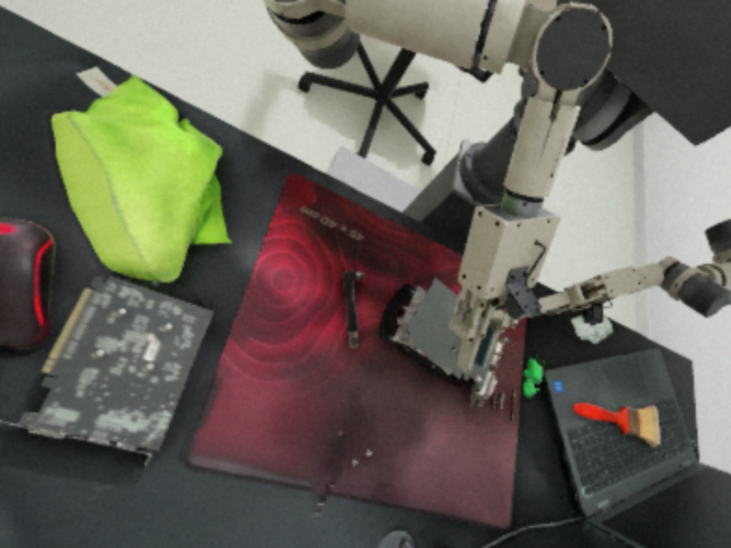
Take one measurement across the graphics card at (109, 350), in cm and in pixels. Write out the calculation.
Real span ≈ 17.3 cm
Edge pixels: (75, 438), (138, 278)
Span in the image = √((138 - 75)² + (438 - 278)²) = 172 px
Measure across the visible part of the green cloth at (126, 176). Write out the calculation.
Real span ≈ 16.7 cm
Edge pixels: (71, 206), (203, 135)
Span in the image = √((203 - 71)² + (206 - 135)²) = 150 px
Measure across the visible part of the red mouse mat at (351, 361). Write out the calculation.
Real span ≈ 43.6 cm
Edge pixels: (236, 318), (517, 423)
Span in the image = √((517 - 236)² + (423 - 318)²) = 300 px
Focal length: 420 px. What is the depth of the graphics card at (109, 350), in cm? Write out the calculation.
Depth = focal length × real span / span in the image = 420 × 17.3 / 172 = 42.2 cm
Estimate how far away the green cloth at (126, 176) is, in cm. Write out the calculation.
Depth = focal length × real span / span in the image = 420 × 16.7 / 150 = 46.8 cm
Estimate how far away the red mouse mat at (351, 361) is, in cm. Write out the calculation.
Depth = focal length × real span / span in the image = 420 × 43.6 / 300 = 61.0 cm
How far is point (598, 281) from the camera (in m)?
0.661
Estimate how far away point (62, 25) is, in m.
1.195
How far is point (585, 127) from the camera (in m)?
0.651
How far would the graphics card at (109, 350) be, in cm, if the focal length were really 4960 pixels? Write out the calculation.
Depth = focal length × real span / span in the image = 4960 × 17.3 / 172 = 498.9 cm
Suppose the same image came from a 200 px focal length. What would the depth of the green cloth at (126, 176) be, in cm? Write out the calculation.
Depth = focal length × real span / span in the image = 200 × 16.7 / 150 = 22.3 cm
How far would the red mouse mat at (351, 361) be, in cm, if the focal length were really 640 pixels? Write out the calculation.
Depth = focal length × real span / span in the image = 640 × 43.6 / 300 = 93.0 cm
